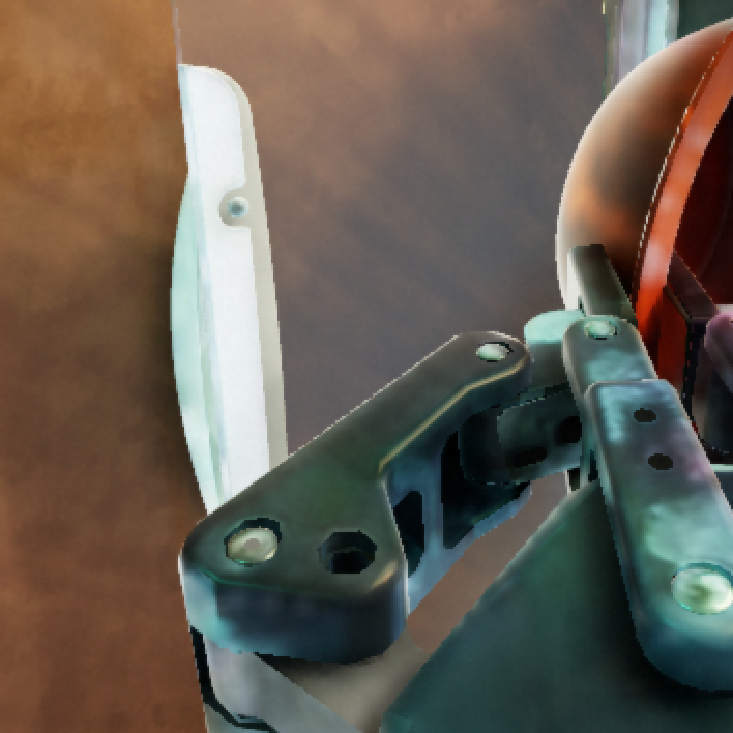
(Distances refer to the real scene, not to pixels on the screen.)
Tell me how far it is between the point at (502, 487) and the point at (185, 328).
5.3 inches

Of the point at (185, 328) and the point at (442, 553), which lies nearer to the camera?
the point at (442, 553)

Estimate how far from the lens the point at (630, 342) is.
4.5 inches

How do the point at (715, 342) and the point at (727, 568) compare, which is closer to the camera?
the point at (727, 568)

